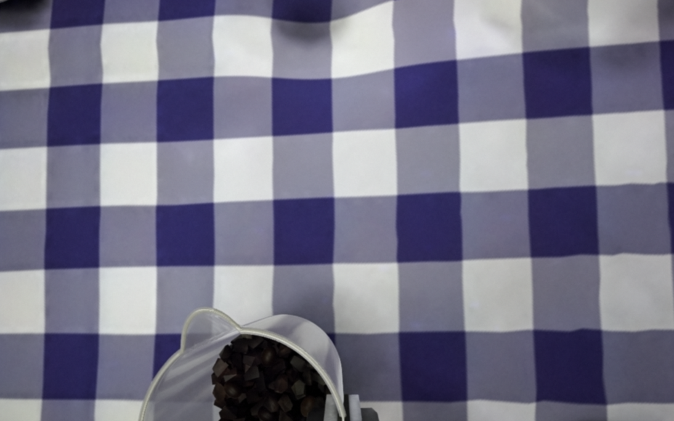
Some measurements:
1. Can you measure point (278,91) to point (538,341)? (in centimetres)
approx 23.0 cm
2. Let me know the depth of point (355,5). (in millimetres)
Point (355,5) sits about 297 mm away.
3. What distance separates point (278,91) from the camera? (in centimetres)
Maybe 30.0 cm.
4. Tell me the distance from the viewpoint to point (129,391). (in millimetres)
Point (129,391) sits about 300 mm away.
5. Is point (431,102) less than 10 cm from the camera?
No
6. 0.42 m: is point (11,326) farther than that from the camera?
No
